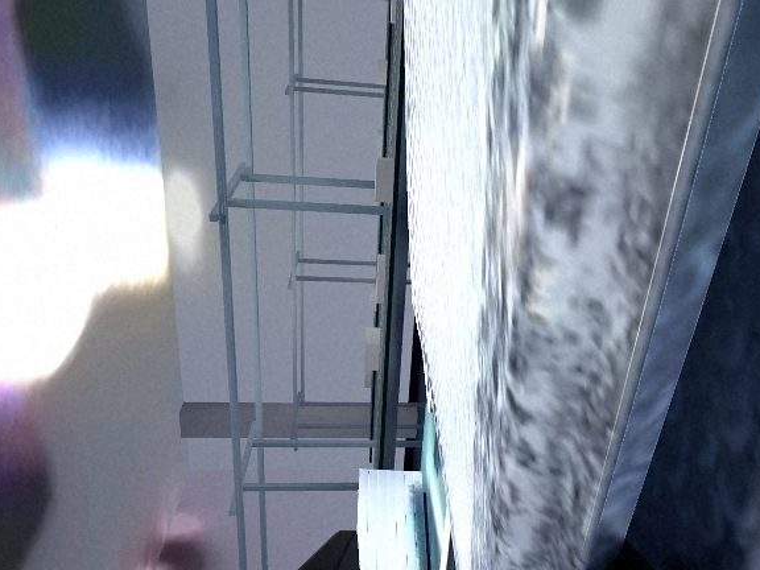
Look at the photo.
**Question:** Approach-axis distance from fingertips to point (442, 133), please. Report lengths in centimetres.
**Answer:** Around 4.6 cm

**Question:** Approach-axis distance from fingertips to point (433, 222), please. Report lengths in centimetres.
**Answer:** Around 7.8 cm

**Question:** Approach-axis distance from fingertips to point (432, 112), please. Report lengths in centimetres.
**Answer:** Around 6.8 cm

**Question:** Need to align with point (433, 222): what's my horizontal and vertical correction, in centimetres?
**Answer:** 1.1 cm left; 3.2 cm up

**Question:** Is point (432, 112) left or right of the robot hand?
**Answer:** Left

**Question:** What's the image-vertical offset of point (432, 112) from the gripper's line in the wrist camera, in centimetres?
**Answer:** 6.0 cm up

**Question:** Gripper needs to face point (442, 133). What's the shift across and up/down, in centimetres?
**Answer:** 0.7 cm left; 5.9 cm up

